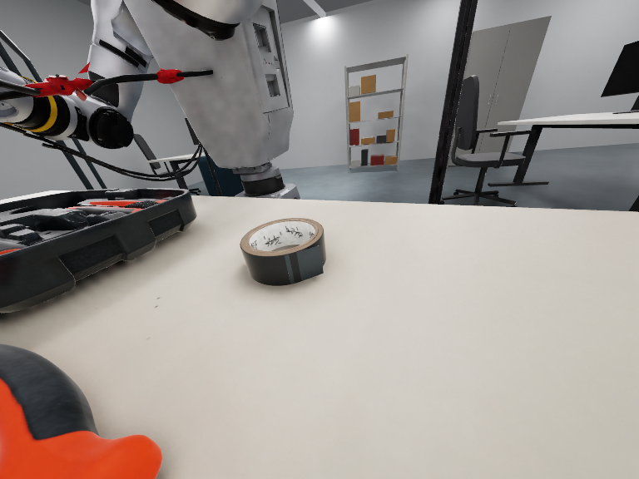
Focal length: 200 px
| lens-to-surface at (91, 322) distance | 9.3 cm |
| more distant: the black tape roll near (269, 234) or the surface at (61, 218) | the surface at (61, 218) |
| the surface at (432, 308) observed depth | 8.1 cm |
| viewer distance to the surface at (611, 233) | 11.3 cm |
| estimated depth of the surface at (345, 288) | 9.6 cm |
